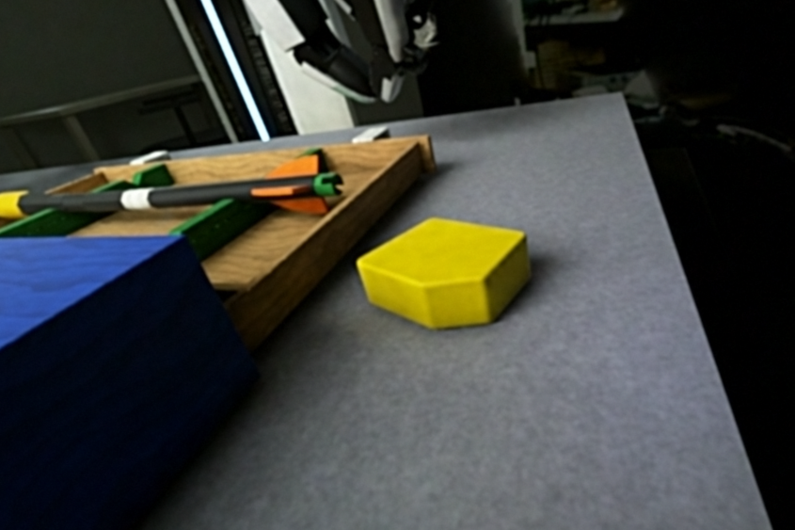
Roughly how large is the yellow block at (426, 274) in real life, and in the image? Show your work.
Physical span ≈ 5.9 cm
Edges: (363, 281), (529, 264)
Span in pixels = √((529 - 363)² + (281 - 264)²) = 167 px
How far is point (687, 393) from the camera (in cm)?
10.6
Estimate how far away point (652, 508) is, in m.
0.085
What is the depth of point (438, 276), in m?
0.137
